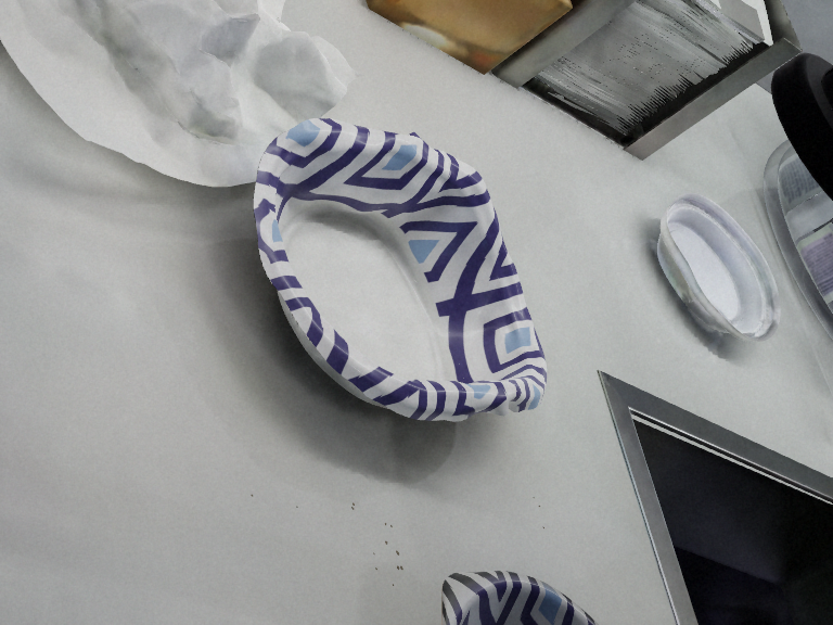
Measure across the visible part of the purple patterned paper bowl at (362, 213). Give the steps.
True span ≈ 12.3 cm
Opposite edges: (340, 121), (440, 419)
Span in the image = √((440 − 340)² + (419 − 121)²) = 314 px
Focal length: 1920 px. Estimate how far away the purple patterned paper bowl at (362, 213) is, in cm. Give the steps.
Depth = focal length × true span ÷ span in the image = 1920 × 12.3 ÷ 314 = 75.2 cm
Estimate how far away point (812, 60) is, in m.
0.316
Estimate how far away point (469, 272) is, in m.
0.815
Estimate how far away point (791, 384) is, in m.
1.091
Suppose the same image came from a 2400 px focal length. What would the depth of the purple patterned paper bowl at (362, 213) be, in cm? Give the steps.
Depth = focal length × true span ÷ span in the image = 2400 × 12.3 ÷ 314 = 94.0 cm
